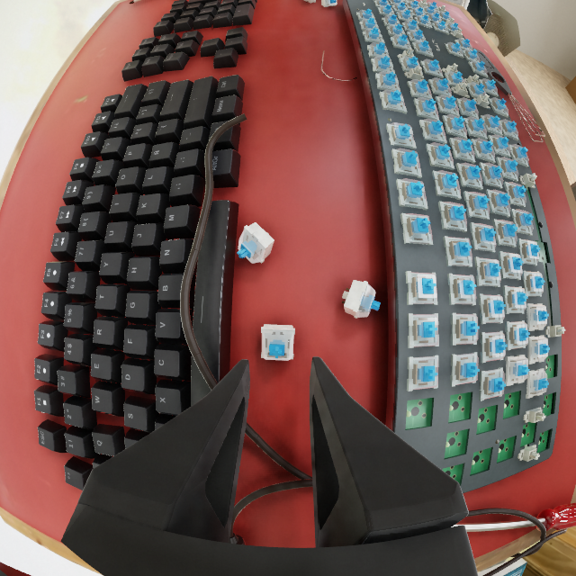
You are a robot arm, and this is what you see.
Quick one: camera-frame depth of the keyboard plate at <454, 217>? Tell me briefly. The keyboard plate at <454, 217> sits 124 millimetres from the camera.
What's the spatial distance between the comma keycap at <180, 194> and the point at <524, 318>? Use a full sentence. From the comma keycap at <180, 194> to the point at <524, 318> it is 201 millimetres.
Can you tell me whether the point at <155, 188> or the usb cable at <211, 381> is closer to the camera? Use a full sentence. Between the point at <155, 188> and the usb cable at <211, 381>, the lens is nearest to the usb cable at <211, 381>.
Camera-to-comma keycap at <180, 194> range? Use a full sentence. In camera coordinates, the comma keycap at <180, 194> has a depth of 143 millimetres.
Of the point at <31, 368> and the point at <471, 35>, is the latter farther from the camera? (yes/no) yes
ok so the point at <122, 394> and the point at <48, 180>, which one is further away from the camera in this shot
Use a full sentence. Of the point at <122, 394> and the point at <48, 180>, the one sitting further away is the point at <48, 180>.
